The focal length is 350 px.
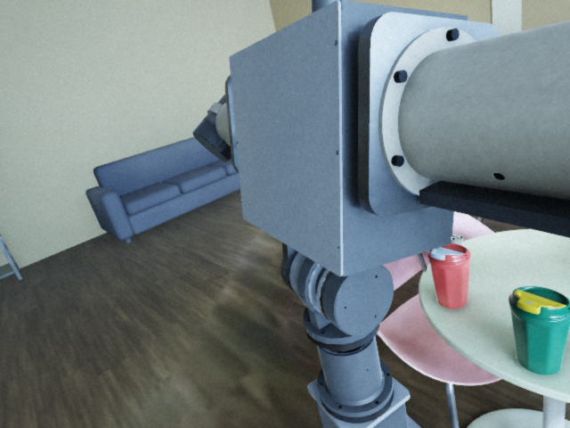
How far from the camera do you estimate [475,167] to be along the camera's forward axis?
0.264 metres

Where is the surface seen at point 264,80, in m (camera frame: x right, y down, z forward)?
(-0.026, -0.172, 0.453)

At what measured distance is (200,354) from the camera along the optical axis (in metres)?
1.893

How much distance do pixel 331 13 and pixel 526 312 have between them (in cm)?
54.4

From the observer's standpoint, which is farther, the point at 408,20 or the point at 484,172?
the point at 408,20

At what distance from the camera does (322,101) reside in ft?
1.145

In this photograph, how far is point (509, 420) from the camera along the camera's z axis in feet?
3.890

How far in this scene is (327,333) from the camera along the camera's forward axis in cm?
53.9

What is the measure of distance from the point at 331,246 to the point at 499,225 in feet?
8.198

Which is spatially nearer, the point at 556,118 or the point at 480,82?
the point at 556,118

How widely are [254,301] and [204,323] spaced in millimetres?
331

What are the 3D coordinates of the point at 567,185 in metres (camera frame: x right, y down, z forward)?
(0.176, -0.017, 0.218)

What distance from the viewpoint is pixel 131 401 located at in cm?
169.1

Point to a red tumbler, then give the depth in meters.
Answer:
[456, 292], 0.771 meters

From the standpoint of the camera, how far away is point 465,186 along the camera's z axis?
320 millimetres

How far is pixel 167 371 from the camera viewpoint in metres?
1.829

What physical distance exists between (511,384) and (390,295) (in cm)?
120.1

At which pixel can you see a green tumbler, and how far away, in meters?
(535, 337), 0.571 meters
